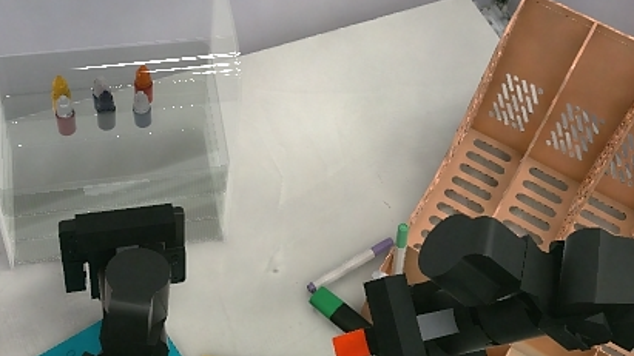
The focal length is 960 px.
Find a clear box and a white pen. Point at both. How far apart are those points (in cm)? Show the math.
Clear box: at (119, 124), depth ≈ 92.0 cm
White pen: at (329, 275), depth ≈ 113.0 cm
Difference across the image ≈ 27.5 cm
Depth difference = 113.0 - 92.0 = 21.0 cm
Distance = sqrt(difference across the image^2 + depth difference^2) = sqrt(27.5^2 + 21.0^2) = 34.6 cm
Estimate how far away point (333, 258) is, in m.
1.16
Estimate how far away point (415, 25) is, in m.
1.41
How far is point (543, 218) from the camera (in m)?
1.21
